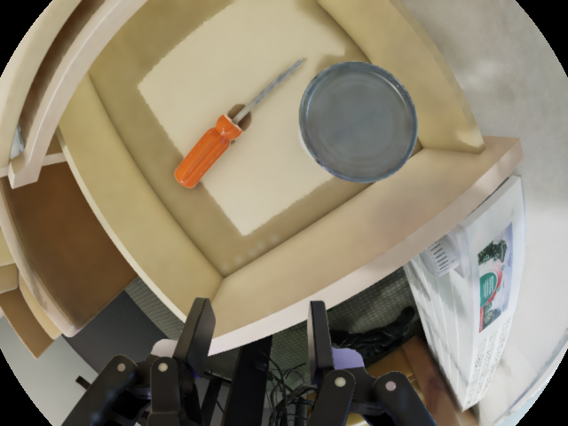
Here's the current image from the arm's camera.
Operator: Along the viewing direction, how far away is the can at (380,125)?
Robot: 11.5 cm
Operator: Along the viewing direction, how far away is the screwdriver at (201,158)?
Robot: 20.7 cm
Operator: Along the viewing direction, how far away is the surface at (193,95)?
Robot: 21.2 cm
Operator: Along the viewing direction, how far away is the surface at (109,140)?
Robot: 20.7 cm
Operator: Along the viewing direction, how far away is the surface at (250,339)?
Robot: 15.7 cm
